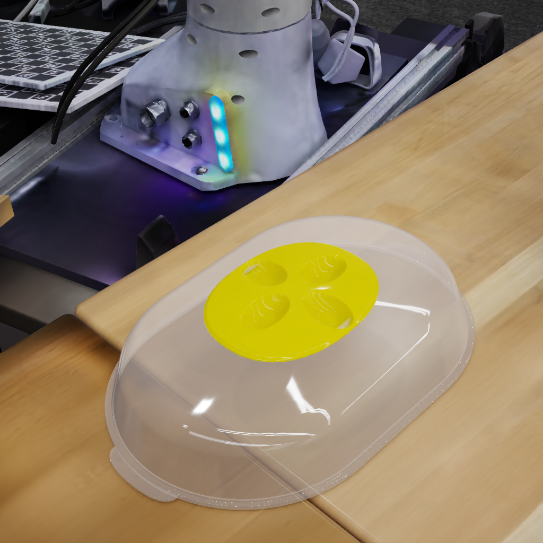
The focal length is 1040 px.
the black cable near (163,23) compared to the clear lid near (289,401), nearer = The clear lid
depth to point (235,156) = 93.6cm
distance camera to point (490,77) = 88.1cm
